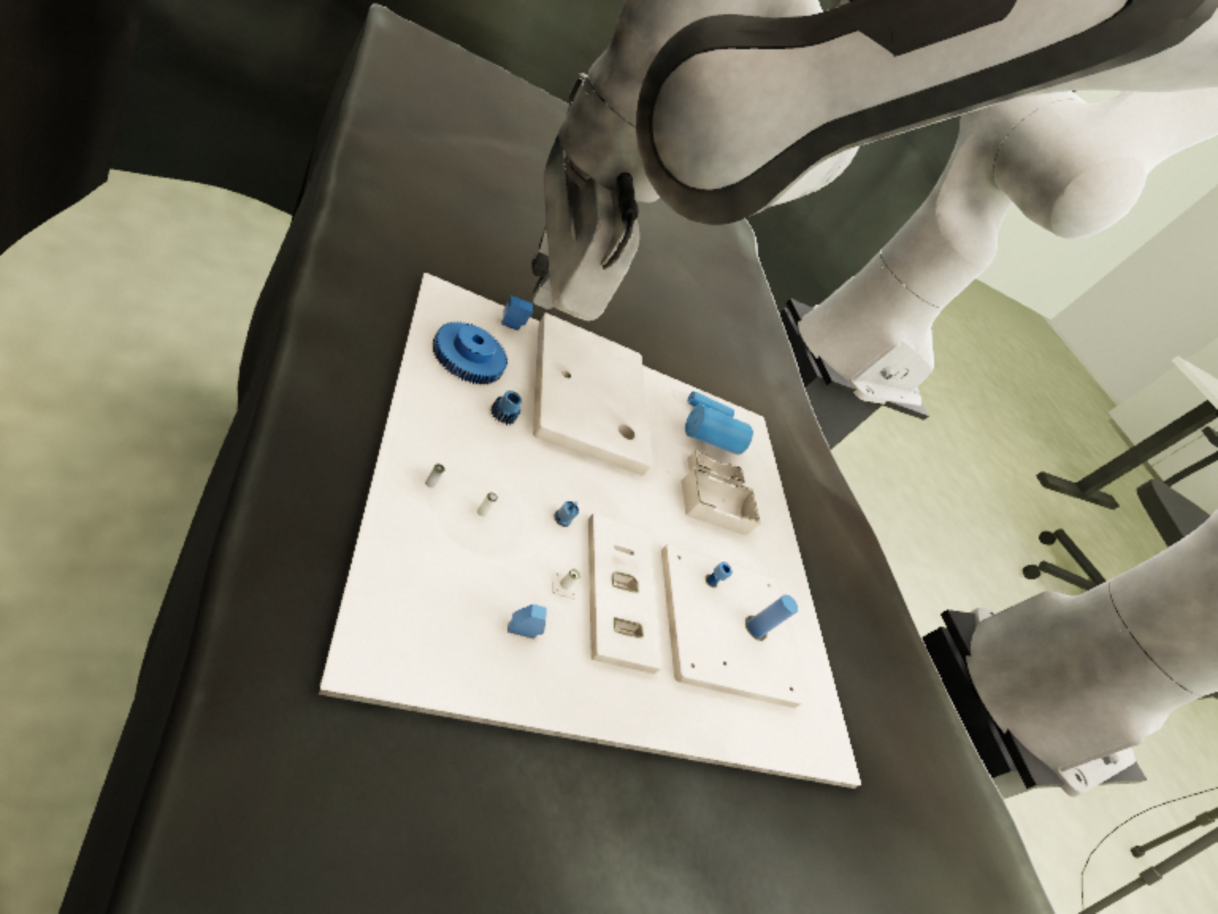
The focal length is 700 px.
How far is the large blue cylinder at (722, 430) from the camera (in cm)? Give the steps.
Physical span ≈ 6.5 cm
Endpoints: (687, 417), (750, 442)
Span in the image = √((750 − 687)² + (442 − 417)²) = 68 px
Distance = focal length × physical span ÷ span in the image = 700 × 6.5 ÷ 68 = 66.9 cm
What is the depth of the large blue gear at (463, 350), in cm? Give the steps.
Physical span ≈ 6.1 cm
Endpoints: (434, 335), (503, 370)
Span in the image = √((503 − 434)² + (370 − 335)²) = 77 px
Distance = focal length × physical span ÷ span in the image = 700 × 6.1 ÷ 77 = 55.5 cm
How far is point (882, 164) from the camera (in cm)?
169.5
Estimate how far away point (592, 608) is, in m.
0.48
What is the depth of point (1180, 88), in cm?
33.5
